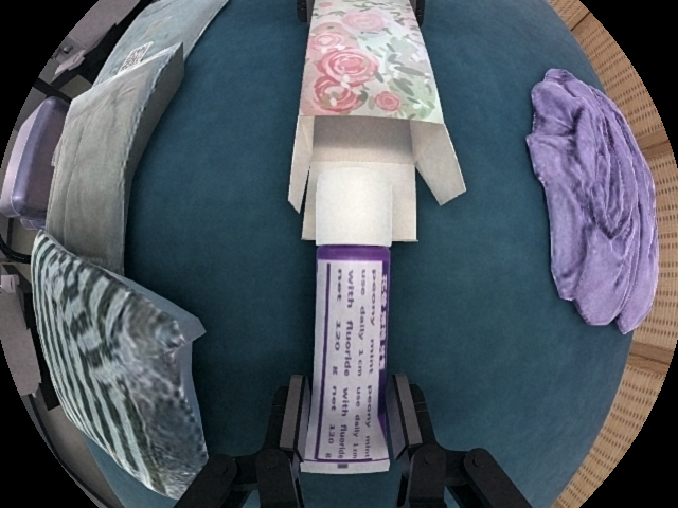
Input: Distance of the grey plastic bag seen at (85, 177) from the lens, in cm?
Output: 10.1 cm or so.
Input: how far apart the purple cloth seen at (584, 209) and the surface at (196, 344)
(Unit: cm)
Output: Roughly 26.3 cm.
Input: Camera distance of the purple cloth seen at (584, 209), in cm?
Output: It's 9.8 cm away.
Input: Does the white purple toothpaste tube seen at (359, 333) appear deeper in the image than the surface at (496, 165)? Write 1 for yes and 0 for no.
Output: 0
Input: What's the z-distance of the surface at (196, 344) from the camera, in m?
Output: That's 0.121 m.
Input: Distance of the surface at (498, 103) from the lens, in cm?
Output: 12.6 cm from the camera.
